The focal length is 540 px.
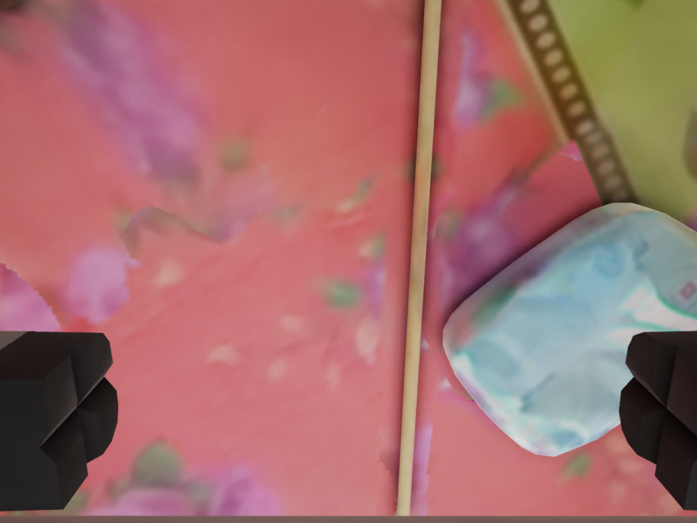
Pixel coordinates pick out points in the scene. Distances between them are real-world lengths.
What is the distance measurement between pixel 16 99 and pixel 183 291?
144 millimetres

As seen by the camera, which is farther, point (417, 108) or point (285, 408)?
point (285, 408)

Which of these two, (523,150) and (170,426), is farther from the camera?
(170,426)

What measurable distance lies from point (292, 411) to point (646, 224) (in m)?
0.242

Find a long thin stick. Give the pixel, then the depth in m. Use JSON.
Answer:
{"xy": [411, 355], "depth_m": 0.341}

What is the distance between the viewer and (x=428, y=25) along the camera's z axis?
11.41 inches

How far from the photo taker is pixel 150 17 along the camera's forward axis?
29.6cm

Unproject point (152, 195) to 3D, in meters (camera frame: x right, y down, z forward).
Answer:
(-0.117, -0.039, 0.323)

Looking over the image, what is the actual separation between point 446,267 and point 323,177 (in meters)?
0.093

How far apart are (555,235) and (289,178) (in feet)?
0.524

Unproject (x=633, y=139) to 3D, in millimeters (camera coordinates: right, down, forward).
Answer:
(165, -71, 314)

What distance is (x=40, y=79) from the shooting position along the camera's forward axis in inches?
12.01

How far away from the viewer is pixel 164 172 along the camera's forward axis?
0.319 meters

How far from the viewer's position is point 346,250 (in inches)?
13.06

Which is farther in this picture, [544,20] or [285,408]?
[285,408]

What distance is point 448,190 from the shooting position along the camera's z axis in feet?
1.055

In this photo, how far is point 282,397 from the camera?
1.177 ft

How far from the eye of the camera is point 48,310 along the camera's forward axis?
1.124ft
